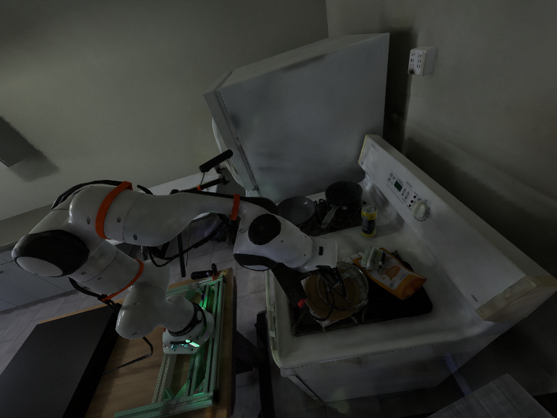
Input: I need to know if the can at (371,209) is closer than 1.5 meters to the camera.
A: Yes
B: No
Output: A
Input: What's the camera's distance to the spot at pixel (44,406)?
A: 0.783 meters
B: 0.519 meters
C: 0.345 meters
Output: A
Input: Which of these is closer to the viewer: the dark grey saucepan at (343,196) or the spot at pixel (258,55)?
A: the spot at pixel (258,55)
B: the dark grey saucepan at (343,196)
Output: B
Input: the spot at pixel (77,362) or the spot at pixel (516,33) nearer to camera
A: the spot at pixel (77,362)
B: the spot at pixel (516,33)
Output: B
